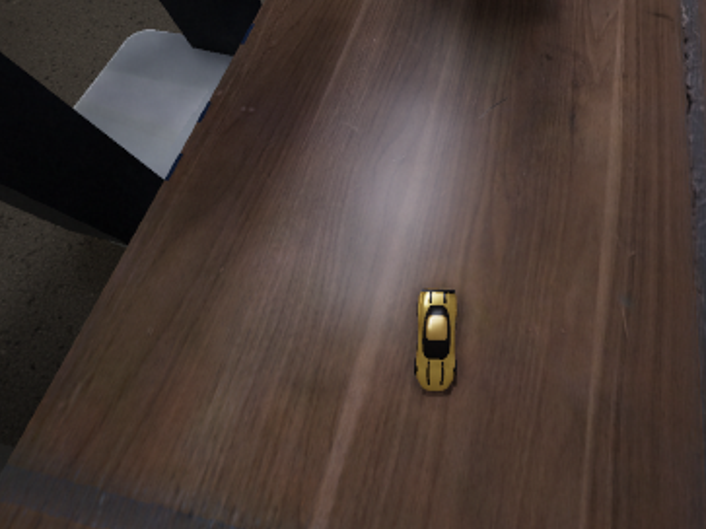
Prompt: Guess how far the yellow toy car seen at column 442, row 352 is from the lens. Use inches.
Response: 12.6

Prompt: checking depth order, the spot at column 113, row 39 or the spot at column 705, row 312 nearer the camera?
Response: spot at column 705, row 312

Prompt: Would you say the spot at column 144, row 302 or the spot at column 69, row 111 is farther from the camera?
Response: spot at column 69, row 111

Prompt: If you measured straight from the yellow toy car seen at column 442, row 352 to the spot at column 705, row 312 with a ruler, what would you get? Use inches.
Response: 8.5

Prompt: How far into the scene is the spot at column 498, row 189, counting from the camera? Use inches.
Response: 14.1

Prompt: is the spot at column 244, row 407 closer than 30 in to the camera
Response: Yes

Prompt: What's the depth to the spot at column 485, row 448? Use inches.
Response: 12.4

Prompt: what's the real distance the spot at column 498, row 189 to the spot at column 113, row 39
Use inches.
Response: 70.0

